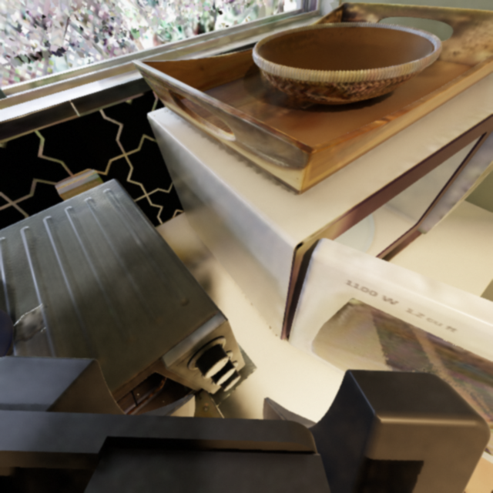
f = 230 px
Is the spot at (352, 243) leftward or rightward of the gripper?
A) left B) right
B) right
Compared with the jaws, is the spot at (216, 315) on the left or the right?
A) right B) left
B) left
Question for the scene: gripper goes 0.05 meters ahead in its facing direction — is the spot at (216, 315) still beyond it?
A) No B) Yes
B) Yes
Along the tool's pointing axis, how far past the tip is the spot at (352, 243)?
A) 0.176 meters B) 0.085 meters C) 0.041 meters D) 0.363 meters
D) 0.363 meters
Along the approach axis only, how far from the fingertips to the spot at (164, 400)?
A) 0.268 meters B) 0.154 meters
B) 0.154 meters
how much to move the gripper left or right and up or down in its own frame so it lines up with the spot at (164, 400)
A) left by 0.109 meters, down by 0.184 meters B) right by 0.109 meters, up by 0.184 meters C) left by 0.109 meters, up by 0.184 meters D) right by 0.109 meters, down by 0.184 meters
A) left by 0.109 meters, down by 0.184 meters
